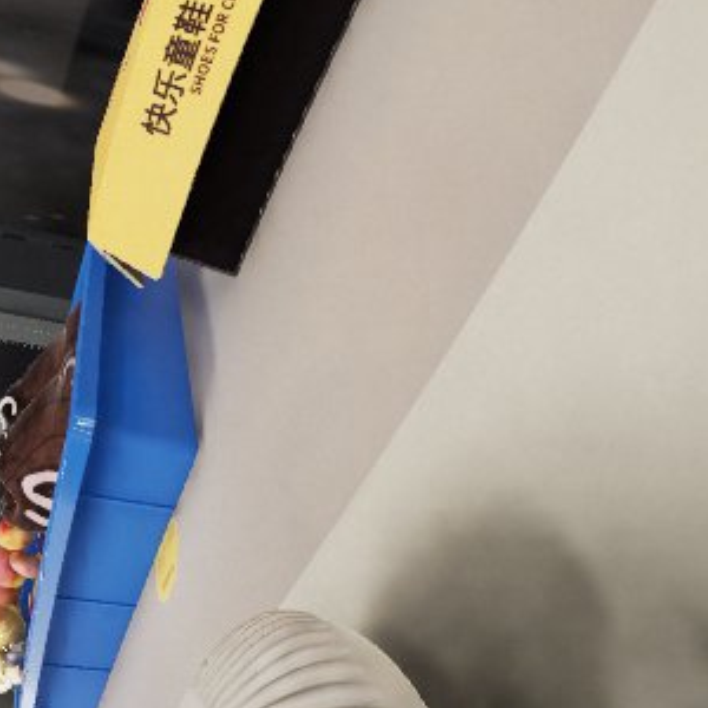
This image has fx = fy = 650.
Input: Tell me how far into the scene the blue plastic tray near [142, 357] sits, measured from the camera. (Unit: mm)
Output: 335 millimeters, roughly.
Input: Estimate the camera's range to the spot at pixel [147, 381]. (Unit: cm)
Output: Approximately 32.0 centimeters.
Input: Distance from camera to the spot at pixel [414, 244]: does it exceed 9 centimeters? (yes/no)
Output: Yes.
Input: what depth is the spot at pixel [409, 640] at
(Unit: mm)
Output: The depth is 129 millimeters.
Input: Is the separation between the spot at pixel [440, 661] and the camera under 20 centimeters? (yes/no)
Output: Yes.
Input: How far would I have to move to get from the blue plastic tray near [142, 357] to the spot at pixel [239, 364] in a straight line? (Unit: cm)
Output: Somewhere around 8.7 centimeters.
